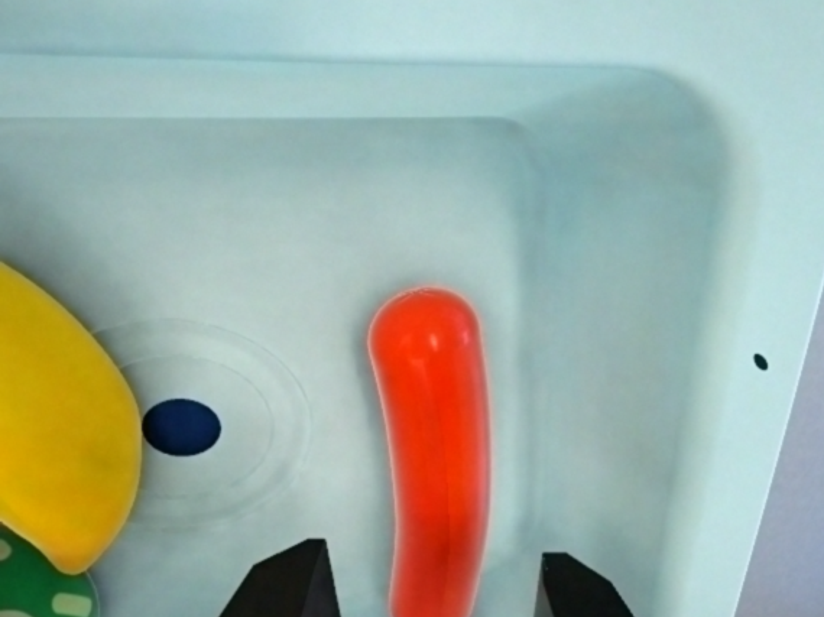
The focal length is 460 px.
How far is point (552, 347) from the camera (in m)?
0.13
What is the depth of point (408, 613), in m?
0.13
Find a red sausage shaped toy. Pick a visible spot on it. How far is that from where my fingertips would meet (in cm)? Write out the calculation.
Where the fingertips would meet: at (435, 583), depth ~ 9.3 cm
Red sausage shaped toy: at (450, 448), depth ~ 10.9 cm
Forward = object depth - fingertip depth = 10.9 - 9.3 = 1.6 cm
Right of the fingertips ~ 0.3 cm
Down from the fingertips ~ -2.2 cm
Distance = sqrt(forward**2 + right**2 + down**2) = sqrt(1.6**2 + 0.3**2 + (-2.2)**2) = 2.7 cm
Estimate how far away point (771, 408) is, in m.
0.09
